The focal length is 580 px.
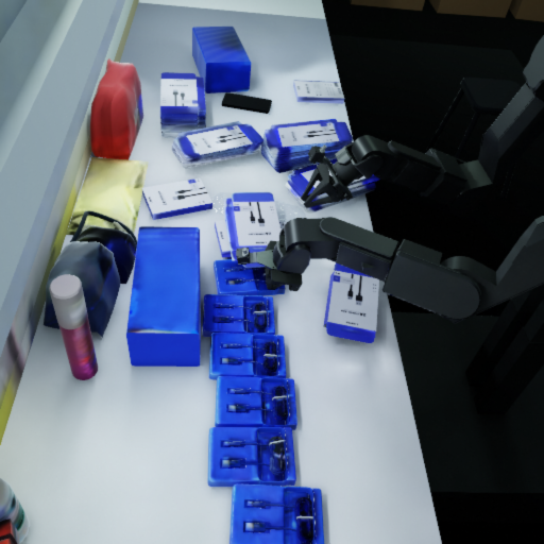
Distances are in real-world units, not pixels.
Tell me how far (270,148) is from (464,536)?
124.3 centimetres

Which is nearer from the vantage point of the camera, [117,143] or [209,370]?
[209,370]

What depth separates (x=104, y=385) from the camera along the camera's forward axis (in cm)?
106.3

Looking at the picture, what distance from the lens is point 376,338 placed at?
120.3 cm

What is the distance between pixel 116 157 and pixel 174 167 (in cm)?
15.6

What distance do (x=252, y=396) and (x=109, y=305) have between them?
346 millimetres

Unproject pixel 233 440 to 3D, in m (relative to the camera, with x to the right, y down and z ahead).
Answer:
(-0.067, 0.292, 0.997)

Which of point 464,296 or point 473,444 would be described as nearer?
point 464,296

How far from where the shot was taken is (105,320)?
113.8 centimetres

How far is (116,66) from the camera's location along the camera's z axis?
4.872 feet

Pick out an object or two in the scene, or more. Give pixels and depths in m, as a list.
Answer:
- upright tube (82, 340): 0.982 m
- blue tray (239, 289): 1.235 m

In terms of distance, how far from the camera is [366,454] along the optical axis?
1021 mm

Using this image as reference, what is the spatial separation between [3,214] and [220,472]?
1.929 ft

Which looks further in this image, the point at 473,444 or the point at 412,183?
the point at 473,444

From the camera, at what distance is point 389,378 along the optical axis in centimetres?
113.6

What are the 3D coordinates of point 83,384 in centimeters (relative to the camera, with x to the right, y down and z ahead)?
(-34.7, 20.6, 106.0)

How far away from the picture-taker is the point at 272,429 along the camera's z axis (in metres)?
1.025

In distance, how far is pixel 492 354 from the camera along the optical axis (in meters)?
1.619
